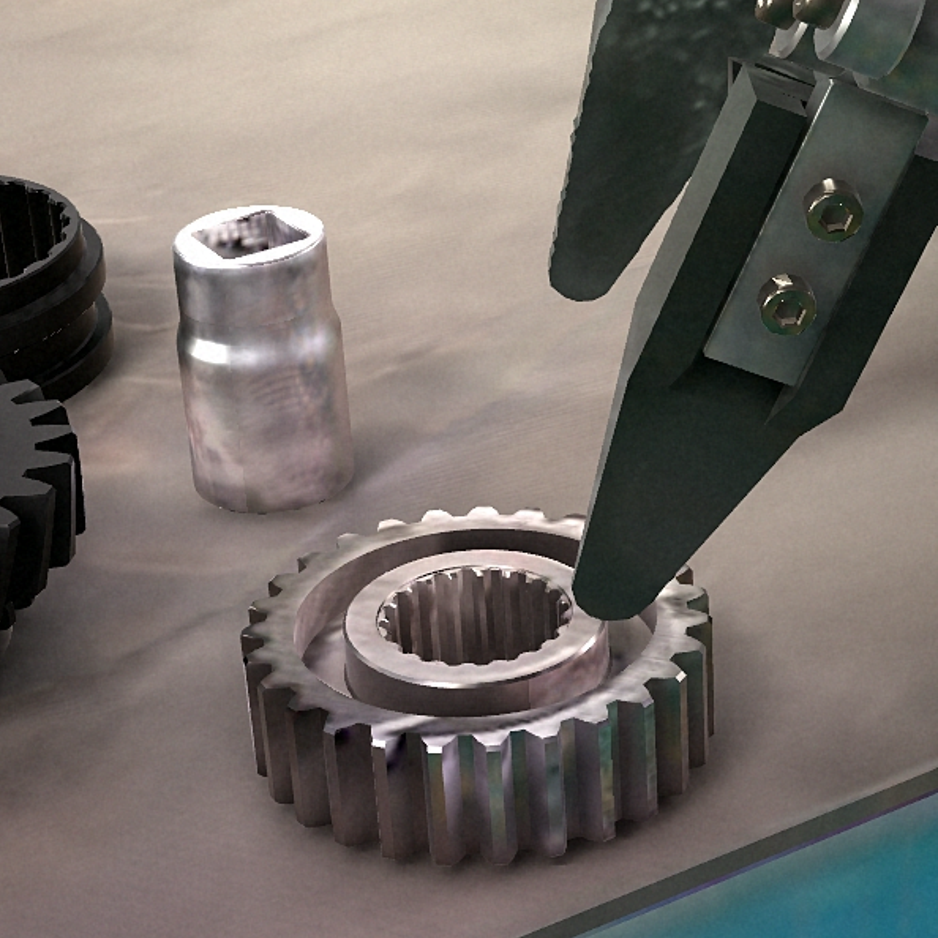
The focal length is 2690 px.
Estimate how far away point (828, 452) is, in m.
0.393
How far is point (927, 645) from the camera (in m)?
0.345
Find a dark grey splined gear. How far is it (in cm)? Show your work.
Pixel: (425, 690)
Edge pixels: (247, 707), (713, 665)
Size in the image = √((713 - 247)² + (707 - 665)²) = 468 px
Physical size ≈ 5.5 cm
Distance from the camera = focal length · physical size / size in the image = 2690 · 5.5 / 468 = 31.6 cm
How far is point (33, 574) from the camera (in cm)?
34.2
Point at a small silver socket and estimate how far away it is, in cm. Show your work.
Pixel: (285, 389)
Edge pixels: (246, 207), (275, 512)
Size in the image = √((275 - 246)² + (512 - 207)²) = 306 px
Physical size ≈ 4.4 cm
Distance from the camera = focal length · physical size / size in the image = 2690 · 4.4 / 306 = 38.7 cm
